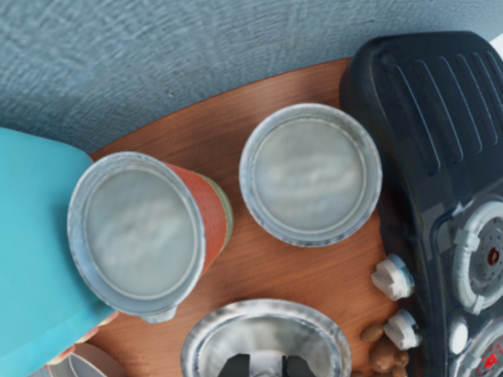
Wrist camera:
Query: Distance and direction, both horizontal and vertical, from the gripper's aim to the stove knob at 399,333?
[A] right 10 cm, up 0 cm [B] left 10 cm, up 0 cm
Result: A
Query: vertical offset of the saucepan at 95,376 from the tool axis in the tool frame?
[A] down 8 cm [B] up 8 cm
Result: A
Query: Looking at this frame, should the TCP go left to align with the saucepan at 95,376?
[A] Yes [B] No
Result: A
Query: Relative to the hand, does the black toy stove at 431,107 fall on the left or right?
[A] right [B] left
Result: A
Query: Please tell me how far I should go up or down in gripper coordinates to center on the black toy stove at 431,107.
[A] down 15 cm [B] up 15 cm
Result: B
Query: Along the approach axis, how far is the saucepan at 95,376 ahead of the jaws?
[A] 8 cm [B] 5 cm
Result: B
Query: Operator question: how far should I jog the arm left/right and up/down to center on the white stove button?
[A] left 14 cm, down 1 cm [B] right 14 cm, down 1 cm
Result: B
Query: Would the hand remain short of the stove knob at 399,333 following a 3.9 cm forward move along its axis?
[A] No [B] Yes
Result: A
